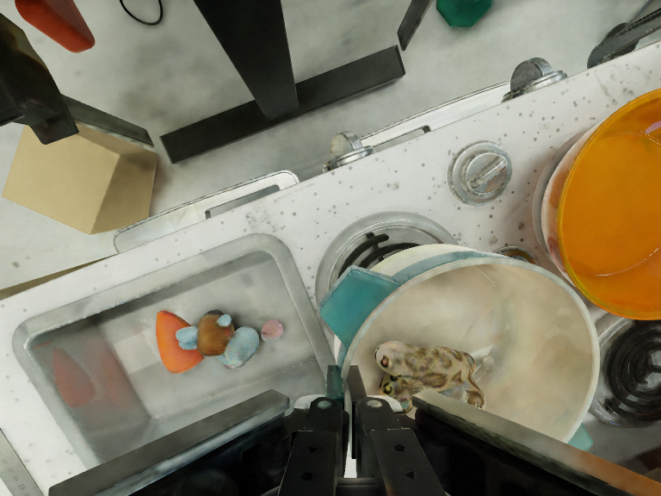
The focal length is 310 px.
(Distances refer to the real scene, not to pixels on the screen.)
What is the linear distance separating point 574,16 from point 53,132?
1099 millimetres

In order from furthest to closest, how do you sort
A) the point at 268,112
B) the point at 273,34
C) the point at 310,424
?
1. the point at 268,112
2. the point at 273,34
3. the point at 310,424

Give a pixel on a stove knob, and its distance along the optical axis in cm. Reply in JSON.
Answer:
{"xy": [484, 170], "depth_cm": 24.3}

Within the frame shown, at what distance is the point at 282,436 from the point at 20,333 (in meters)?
0.30

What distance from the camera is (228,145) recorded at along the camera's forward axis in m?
0.78

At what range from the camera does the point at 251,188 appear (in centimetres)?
37.4

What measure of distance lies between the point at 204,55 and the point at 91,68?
0.27 m

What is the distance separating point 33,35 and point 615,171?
111.7 cm

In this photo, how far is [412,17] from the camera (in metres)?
0.26

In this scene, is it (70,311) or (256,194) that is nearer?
(70,311)

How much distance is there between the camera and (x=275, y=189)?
803 millimetres

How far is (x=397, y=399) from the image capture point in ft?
0.59

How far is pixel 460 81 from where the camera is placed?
0.78 meters

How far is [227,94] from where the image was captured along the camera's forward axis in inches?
29.77

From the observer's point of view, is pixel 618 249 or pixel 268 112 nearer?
pixel 618 249

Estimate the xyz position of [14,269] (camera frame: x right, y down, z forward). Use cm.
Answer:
(-83.0, 5.8, 80.3)

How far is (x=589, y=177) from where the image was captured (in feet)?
0.80

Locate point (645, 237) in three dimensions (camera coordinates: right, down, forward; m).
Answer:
(0.262, -0.009, 0.254)
